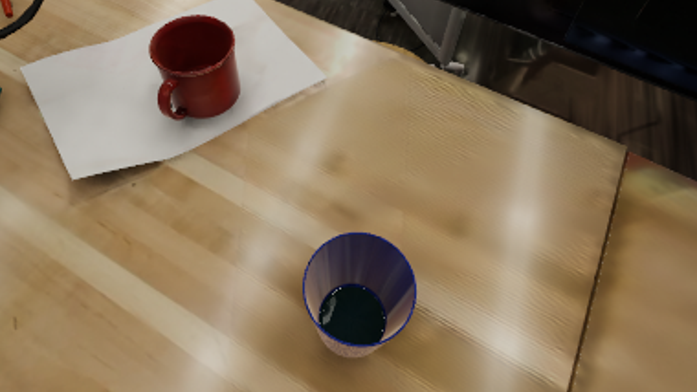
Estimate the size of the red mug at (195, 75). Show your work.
Real span ≈ 11.3 cm
Opposite edges: (187, 16), (201, 118)
Span in pixels = √((201 − 187)² + (118 − 16)²) = 103 px
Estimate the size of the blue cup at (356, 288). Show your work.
Real span ≈ 9.3 cm
Opposite edges: (325, 241), (390, 338)
Span in pixels = √((390 − 325)² + (338 − 241)²) = 117 px
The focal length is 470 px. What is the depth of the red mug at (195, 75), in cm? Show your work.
Depth = focal length × real span / span in pixels = 470 × 11.3 / 103 = 51.6 cm
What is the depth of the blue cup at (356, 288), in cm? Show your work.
Depth = focal length × real span / span in pixels = 470 × 9.3 / 117 = 37.4 cm
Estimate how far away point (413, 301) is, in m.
0.33
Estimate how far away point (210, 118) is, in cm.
53.9
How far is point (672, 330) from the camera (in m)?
0.42
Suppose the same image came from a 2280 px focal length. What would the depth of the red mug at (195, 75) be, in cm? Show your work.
Depth = focal length × real span / span in pixels = 2280 × 11.3 / 103 = 250.1 cm
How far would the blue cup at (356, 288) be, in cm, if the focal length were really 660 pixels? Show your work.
Depth = focal length × real span / span in pixels = 660 × 9.3 / 117 = 52.5 cm
